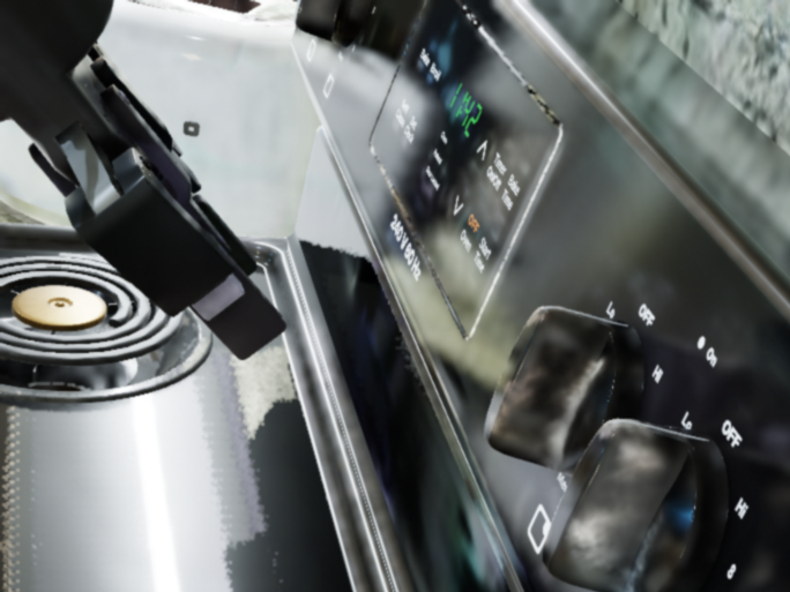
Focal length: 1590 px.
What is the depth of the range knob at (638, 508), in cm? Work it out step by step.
Physical size: about 4.5 cm
Opposite edges: (568, 484), (722, 537)
Apparent size = sqrt((722 - 568)^2 + (537 - 484)^2) = 163 px
Distance from the camera = focal length * physical size / apparent size = 1590 * 4.5 / 163 = 43.9 cm
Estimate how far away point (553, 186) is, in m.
0.60
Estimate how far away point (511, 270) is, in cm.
61.8
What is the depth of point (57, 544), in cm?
78.2
